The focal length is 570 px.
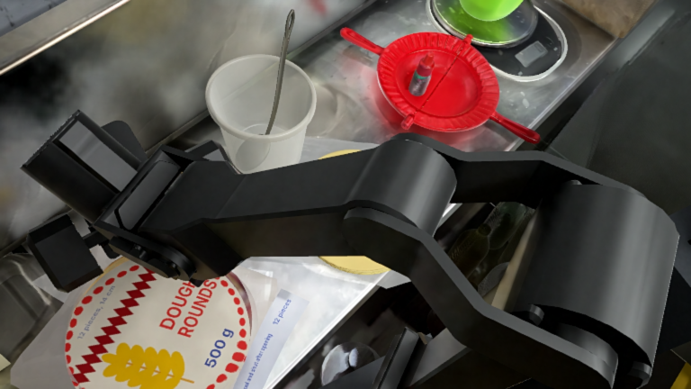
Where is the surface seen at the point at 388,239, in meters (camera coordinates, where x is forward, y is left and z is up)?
(0.233, -0.017, -0.019)

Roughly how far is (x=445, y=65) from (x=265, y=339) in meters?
0.463

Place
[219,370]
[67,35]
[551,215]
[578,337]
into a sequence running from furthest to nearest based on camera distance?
[219,370] → [67,35] → [551,215] → [578,337]

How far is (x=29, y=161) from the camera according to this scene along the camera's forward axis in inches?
15.06

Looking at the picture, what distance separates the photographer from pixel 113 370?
49.1cm

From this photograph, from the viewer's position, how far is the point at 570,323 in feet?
0.680

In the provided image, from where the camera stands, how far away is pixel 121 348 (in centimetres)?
50.0

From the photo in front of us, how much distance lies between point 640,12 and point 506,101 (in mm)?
245

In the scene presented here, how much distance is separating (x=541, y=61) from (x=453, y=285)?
67.0 centimetres

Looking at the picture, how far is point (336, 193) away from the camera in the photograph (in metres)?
0.254

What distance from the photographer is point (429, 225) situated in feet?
0.768

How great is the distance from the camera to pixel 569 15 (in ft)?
2.941

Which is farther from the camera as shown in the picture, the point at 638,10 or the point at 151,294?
the point at 638,10

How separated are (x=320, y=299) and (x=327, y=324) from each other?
0.029 metres

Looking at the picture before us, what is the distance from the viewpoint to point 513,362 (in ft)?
0.745

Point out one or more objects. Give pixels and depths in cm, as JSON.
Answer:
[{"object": "red dough press", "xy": [475, 98], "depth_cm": 76.0}, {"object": "metal spoon", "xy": [285, 44], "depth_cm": 62.5}]

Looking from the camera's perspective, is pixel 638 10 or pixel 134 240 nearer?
pixel 134 240

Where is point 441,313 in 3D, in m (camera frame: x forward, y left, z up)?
(0.238, -0.040, -0.050)
